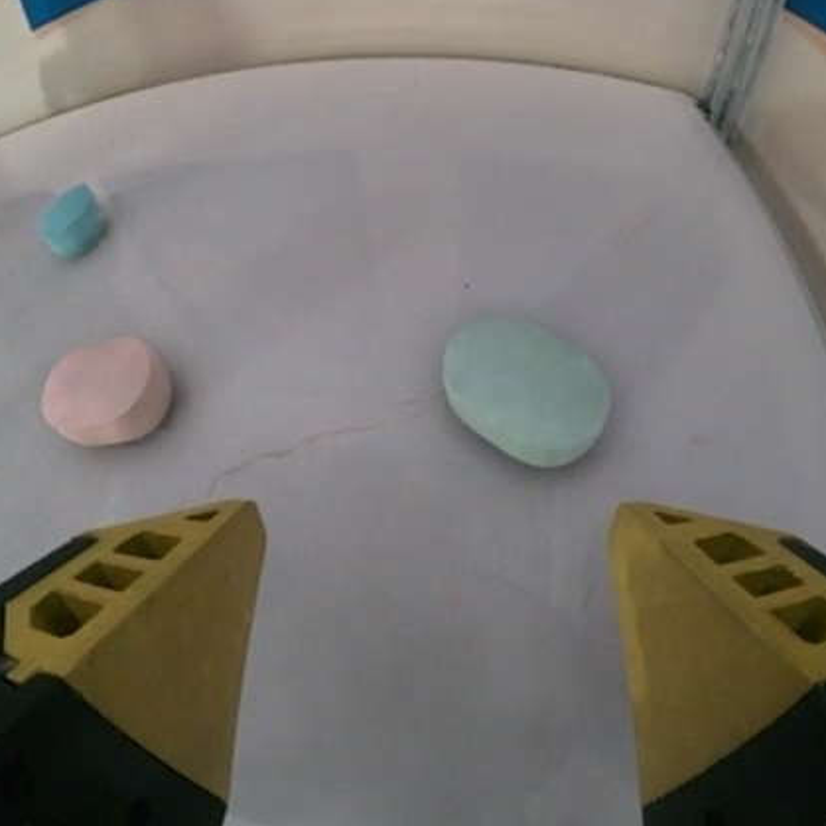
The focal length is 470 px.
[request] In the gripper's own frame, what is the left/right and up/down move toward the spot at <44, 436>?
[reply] 18.6 cm left, 3.1 cm down.
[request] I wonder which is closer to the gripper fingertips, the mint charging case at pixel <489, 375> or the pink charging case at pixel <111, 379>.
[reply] The mint charging case.
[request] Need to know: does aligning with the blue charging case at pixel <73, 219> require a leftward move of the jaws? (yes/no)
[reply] Yes.
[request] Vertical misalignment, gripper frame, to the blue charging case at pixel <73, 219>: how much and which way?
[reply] 5.5 cm up.
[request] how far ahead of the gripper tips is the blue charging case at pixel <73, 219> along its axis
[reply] 16.6 cm.
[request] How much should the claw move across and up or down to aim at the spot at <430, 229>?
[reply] 0.4 cm left, 3.0 cm up.
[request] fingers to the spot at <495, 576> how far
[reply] 5.9 cm.
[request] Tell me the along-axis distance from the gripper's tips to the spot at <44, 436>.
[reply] 6.3 cm.
